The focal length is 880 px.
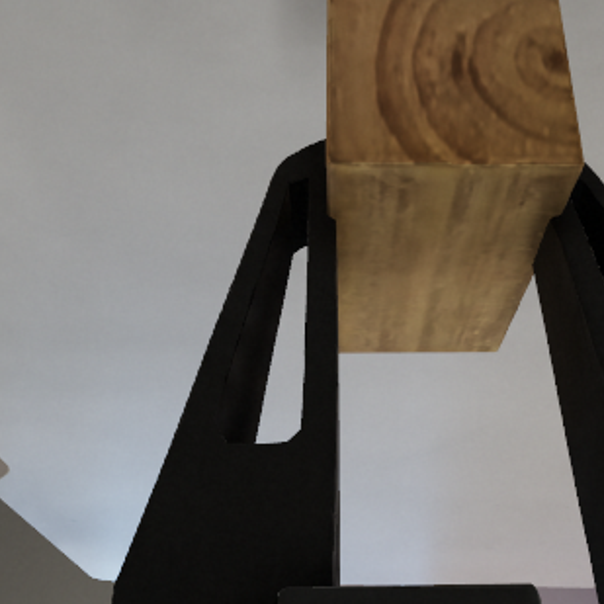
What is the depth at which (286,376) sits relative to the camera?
1.173ft

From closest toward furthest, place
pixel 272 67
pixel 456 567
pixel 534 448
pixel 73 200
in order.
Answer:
pixel 272 67, pixel 73 200, pixel 534 448, pixel 456 567

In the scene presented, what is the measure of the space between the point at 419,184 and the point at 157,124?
0.387 feet

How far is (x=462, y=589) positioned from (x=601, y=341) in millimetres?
37

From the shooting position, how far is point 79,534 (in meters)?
0.68

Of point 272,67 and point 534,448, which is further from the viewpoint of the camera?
point 534,448

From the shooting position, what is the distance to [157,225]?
0.816ft

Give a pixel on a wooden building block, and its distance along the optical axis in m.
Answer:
(483, 139), 0.097 m

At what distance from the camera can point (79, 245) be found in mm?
261

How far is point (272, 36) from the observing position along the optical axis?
17.5 cm

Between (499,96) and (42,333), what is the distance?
10.01 inches

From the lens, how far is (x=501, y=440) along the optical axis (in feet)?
1.42

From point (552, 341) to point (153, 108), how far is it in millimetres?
121

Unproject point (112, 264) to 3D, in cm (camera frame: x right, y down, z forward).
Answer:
(-5.7, -1.2, 27.2)

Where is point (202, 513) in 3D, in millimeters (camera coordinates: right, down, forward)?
(-8, 17, 76)

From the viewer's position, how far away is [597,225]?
4.30 inches

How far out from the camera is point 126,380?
367mm

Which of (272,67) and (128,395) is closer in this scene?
(272,67)
